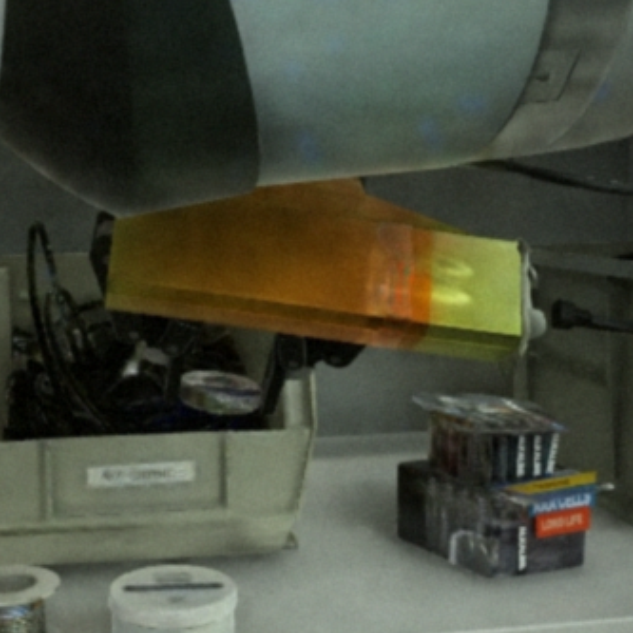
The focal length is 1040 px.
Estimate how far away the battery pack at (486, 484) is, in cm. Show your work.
Physical span ≈ 11.6 cm
Edges: (397, 465), (590, 507)
Span in pixels = √((590 - 397)² + (507 - 465)²) = 198 px
Depth = focal length · physical span / span in pixels = 1040 · 11.6 / 198 = 60.9 cm
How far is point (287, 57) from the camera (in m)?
0.199
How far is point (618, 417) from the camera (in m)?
0.717
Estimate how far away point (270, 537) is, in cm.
62.2
